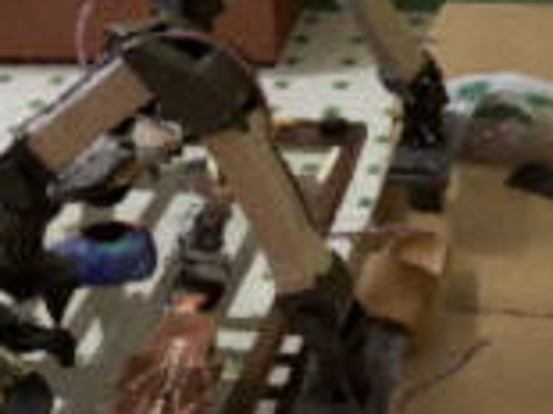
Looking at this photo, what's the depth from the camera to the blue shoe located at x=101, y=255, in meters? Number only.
1.70

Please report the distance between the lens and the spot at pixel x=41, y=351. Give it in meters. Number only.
1.58

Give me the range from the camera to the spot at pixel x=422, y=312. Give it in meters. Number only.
1.71

